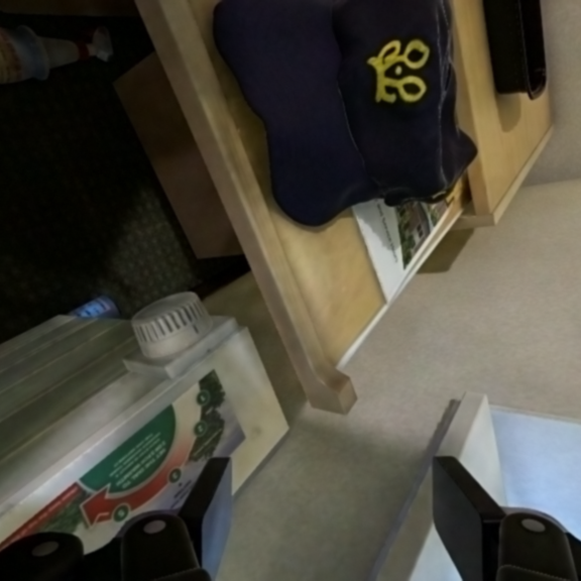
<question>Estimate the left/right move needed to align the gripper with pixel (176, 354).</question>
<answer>11.5 cm to the left</answer>
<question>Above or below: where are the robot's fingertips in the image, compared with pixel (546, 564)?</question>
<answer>Above</answer>
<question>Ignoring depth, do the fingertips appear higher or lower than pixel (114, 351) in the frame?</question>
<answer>Lower</answer>
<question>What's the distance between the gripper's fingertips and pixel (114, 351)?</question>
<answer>Around 34.9 cm</answer>
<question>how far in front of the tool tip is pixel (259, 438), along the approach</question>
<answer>Around 24.9 cm</answer>
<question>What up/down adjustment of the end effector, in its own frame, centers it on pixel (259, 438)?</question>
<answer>7.2 cm down</answer>
